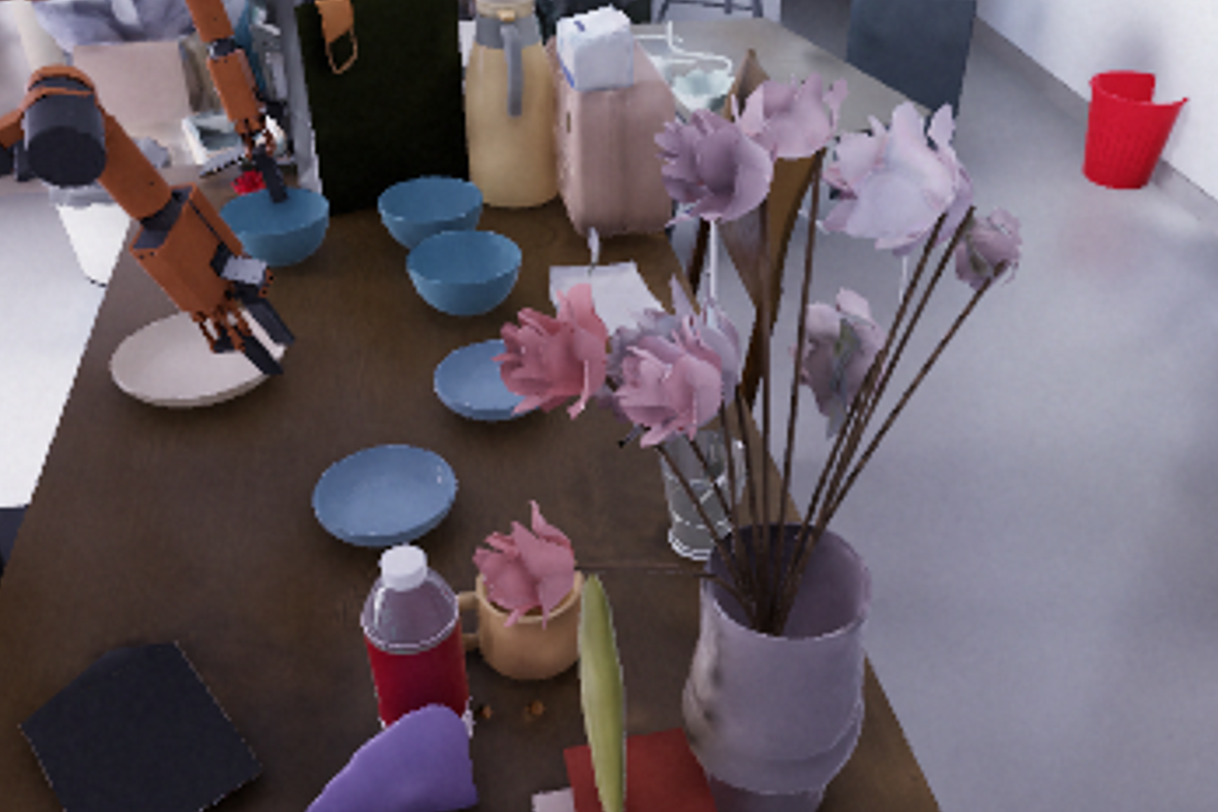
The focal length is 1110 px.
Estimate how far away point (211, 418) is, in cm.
123.4
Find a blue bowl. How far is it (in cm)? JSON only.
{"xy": [477, 267], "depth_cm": 147.8}
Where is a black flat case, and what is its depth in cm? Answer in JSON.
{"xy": [162, 743], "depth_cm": 86.9}
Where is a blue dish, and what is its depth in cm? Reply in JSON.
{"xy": [404, 498], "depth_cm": 112.9}
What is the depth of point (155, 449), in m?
1.186
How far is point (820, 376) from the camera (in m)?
0.800
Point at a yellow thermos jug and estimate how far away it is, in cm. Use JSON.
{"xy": [498, 85], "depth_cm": 156.8}
